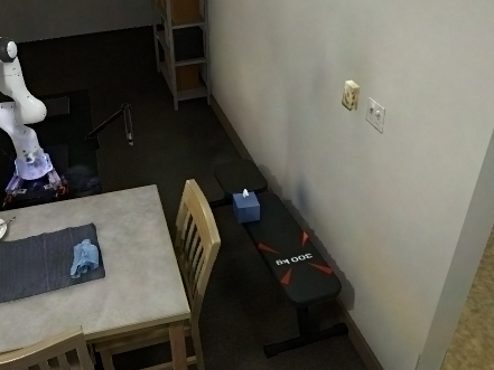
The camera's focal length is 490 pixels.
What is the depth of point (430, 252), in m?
1.691
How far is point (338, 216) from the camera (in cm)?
235.4
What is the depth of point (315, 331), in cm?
247.7
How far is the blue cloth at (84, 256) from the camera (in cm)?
186.8
